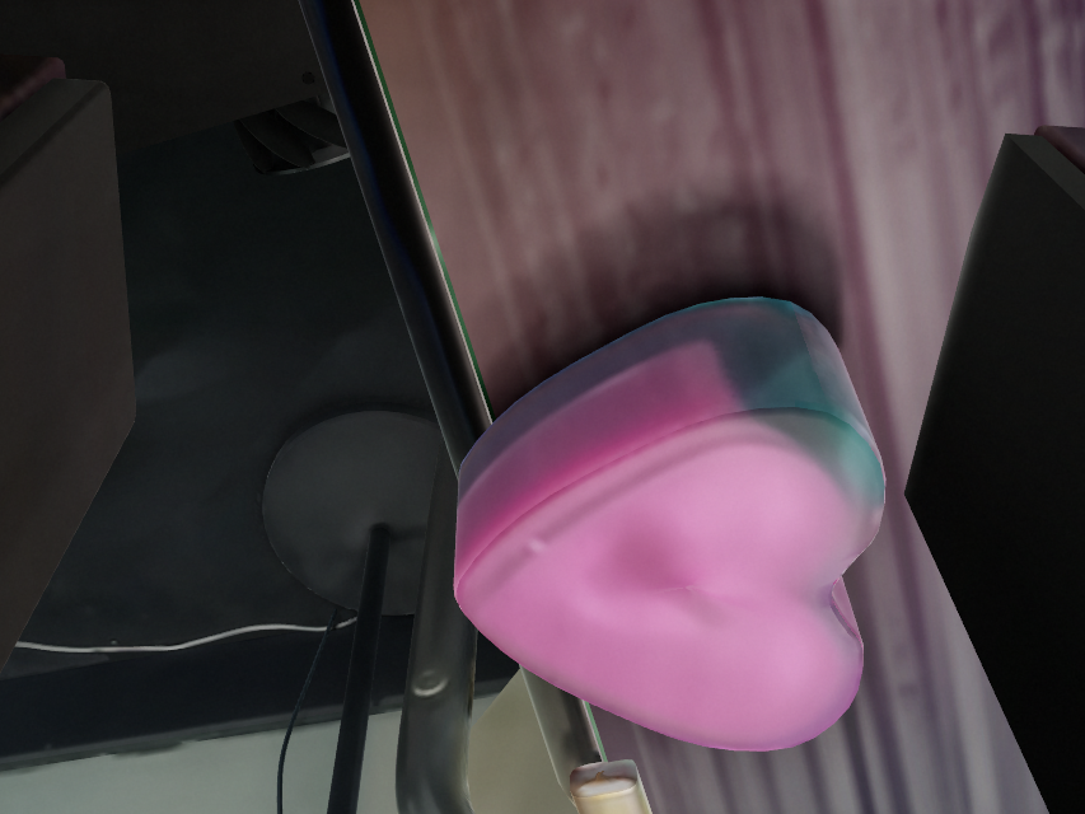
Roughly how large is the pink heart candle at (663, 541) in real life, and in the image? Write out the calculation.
True span ~ 4.6 cm
Opposite edges: (640, 724), (695, 305)
Apparent span = sqrt((695 - 640)**2 + (724 - 305)**2) = 423 px
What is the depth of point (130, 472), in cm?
149.4
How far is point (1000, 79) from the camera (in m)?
0.128
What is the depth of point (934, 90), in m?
0.129
